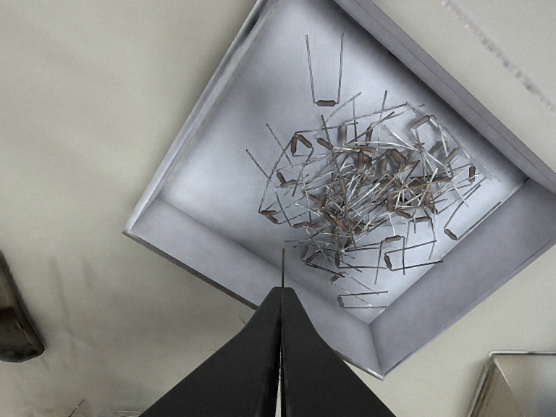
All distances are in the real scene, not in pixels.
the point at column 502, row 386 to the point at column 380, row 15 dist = 7.6 inches
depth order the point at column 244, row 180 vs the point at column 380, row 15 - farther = The point at column 244, row 180
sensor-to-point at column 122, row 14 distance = 4.9 inches
